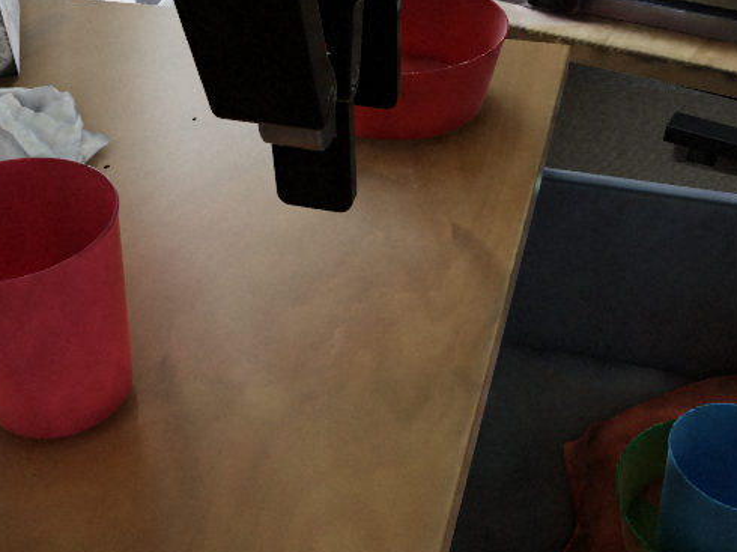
the blue cup at <725, 462> distance from viewpoint	0.552 m
the red cup at <2, 285> ↔ the blue cup at <725, 462> distance	0.418 m
camera depth of the green bowl at <632, 465>	0.573 m
the spot at <109, 497> distance to camera	0.340 m
